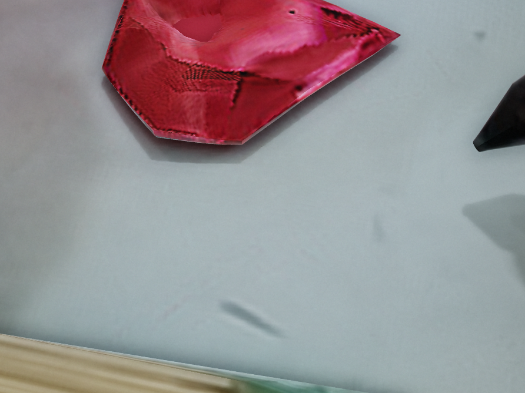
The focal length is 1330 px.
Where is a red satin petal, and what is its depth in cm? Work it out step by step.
Position in the image: (214, 39)
Opposite edges: (104, 56), (357, 64)
Size in pixels = √((357 - 104)² + (64 - 56)²) = 253 px
Physical size ≈ 4.9 cm
Depth = focal length · physical size / size in pixels = 1330 · 4.9 / 253 = 25.8 cm
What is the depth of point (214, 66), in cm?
25.4
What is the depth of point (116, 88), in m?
0.25
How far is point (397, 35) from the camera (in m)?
0.27
